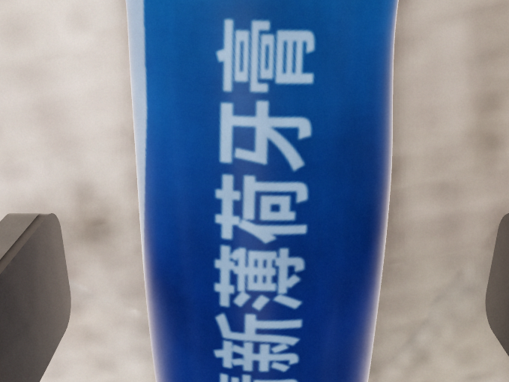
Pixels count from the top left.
gripper translation to the spot at (462, 2) = 3 cm right, 4 cm up and 2 cm forward.
gripper translation to the spot at (39, 109) = 4 cm left, 2 cm up and 2 cm forward.
gripper translation to the spot at (430, 378) = 4 cm right, 4 cm down and 2 cm forward.
